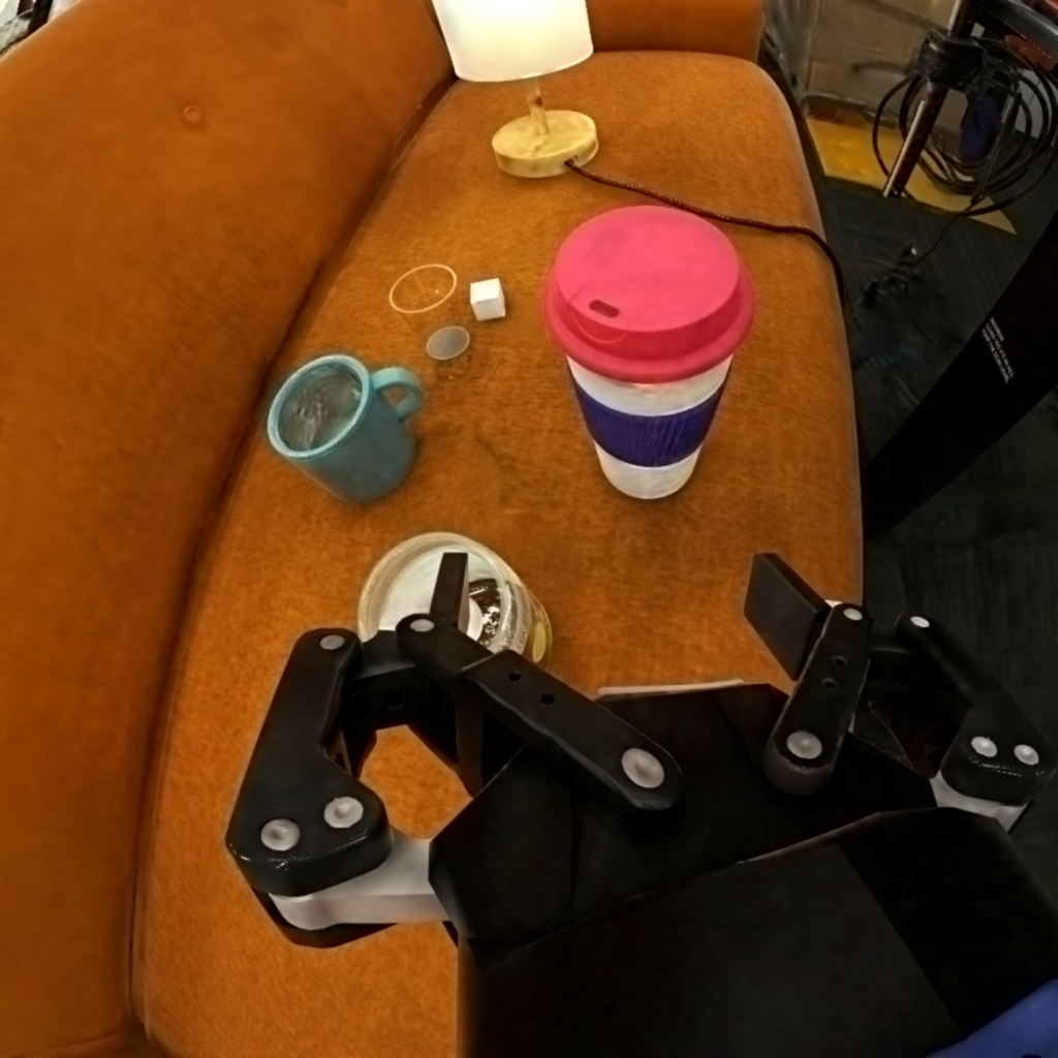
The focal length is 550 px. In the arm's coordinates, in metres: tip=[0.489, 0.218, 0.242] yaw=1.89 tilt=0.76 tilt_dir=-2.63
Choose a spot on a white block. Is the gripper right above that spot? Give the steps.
White block: at (490, 291)
Spot straight below the gripper: (612, 641)
Gap right in the image: about -0.079 m
Gap up in the image: about 0.284 m
Image right, in the arm's axes = (cos(yaw), sin(yaw)) = (cos(1.89), sin(1.89)) = (-0.314, 0.949)
Image up, in the arm's axes = (-sin(yaw), cos(yaw)) = (-0.949, -0.314)
Move = gap right * image right + gap up * image up = -0.079 * (-0.314, 0.949) + 0.284 * (-0.949, -0.314) = (-0.245, -0.164) m
Target = tip + move = (0.489, 0.218) + (-0.245, -0.164) = (0.244, 0.054) m
Length of the move = sqrt((-0.245)^2 + (-0.164)^2) = 0.295 m
Lined up (within 0.02 m)? 0.295 >= 0.02, so no
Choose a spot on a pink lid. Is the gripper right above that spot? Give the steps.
Pink lid: at (619, 278)
Spot straight below the gripper: (612, 641)
Gap right in the image: about 0.014 m
Gap up in the image: about 0.122 m
Image right, in the arm's axes = (cos(yaw), sin(yaw)) = (cos(1.89), sin(1.89)) = (-0.314, 0.949)
Image up, in the arm's axes = (-sin(yaw), cos(yaw)) = (-0.949, -0.314)
Move = gap right * image right + gap up * image up = 0.014 * (-0.314, 0.949) + 0.122 * (-0.949, -0.314) = (-0.120, -0.025) m
Target = tip + move = (0.489, 0.218) + (-0.120, -0.025) = (0.369, 0.193) m
Length of the move = sqrt((-0.120)^2 + (-0.025)^2) = 0.123 m
Lined up (within 0.02 m)? 0.123 >= 0.02, so no
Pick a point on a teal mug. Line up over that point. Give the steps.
Teal mug: at (360, 431)
Spot straight below the gripper: (612, 641)
Gap right in the image: about -0.149 m
Gap up in the image: about 0.126 m
Image right, in the arm's axes = (cos(yaw), sin(yaw)) = (cos(1.89), sin(1.89)) = (-0.314, 0.949)
Image up, in the arm's axes = (-sin(yaw), cos(yaw)) = (-0.949, -0.314)
Move = gap right * image right + gap up * image up = -0.149 * (-0.314, 0.949) + 0.126 * (-0.949, -0.314) = (-0.073, -0.181) m
Target = tip + move = (0.489, 0.218) + (-0.073, -0.181) = (0.416, 0.037) m
Length of the move = sqrt((-0.073)^2 + (-0.181)^2) = 0.195 m
Lined up already (within 0.02 m)? 0.195 >= 0.02, so no
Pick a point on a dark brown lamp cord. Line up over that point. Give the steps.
Dark brown lamp cord: at (719, 218)
Spot straight below the gripper: (612, 641)
Gap right in the image: about 0.134 m
Gap up in the image: about 0.372 m
Image right, in the arm's axes = (cos(yaw), sin(yaw)) = (cos(1.89), sin(1.89)) = (-0.314, 0.949)
Image up, in the arm's axes = (-sin(yaw), cos(yaw)) = (-0.949, -0.314)
Move = gap right * image right + gap up * image up = 0.134 * (-0.314, 0.949) + 0.372 * (-0.949, -0.314) = (-0.395, 0.010) m
Target = tip + move = (0.489, 0.218) + (-0.395, 0.010) = (0.094, 0.228) m
Length of the move = sqrt((-0.395)^2 + 0.010^2) = 0.395 m
Lined up already (within 0.02 m)? 0.395 >= 0.02, so no
